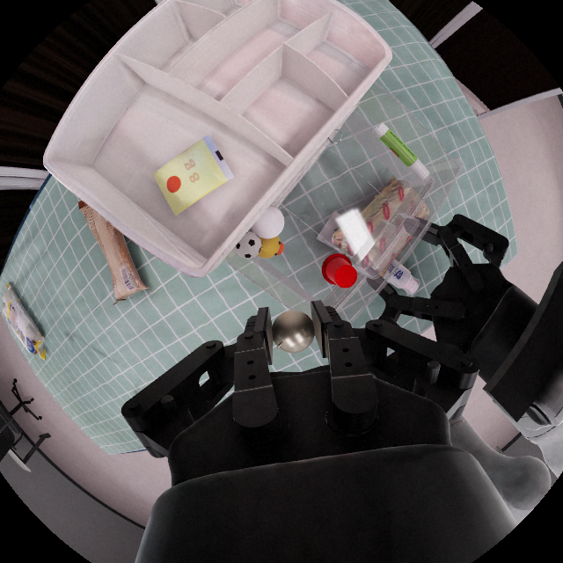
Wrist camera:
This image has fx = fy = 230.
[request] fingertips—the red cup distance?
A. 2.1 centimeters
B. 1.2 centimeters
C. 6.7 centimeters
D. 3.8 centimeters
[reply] C. 6.7 centimeters
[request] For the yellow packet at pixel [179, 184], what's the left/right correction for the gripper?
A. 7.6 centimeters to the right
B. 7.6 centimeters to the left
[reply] B. 7.6 centimeters to the left
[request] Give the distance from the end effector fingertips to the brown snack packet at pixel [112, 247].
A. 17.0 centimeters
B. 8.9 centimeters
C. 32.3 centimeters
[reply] C. 32.3 centimeters
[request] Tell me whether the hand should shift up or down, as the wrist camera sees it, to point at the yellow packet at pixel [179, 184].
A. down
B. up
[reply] B. up
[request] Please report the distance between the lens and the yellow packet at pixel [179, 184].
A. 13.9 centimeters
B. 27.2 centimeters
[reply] A. 13.9 centimeters
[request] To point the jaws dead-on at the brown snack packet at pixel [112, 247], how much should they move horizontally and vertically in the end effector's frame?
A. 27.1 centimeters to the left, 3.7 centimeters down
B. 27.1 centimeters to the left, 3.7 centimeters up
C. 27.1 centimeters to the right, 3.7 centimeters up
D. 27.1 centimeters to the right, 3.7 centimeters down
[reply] B. 27.1 centimeters to the left, 3.7 centimeters up
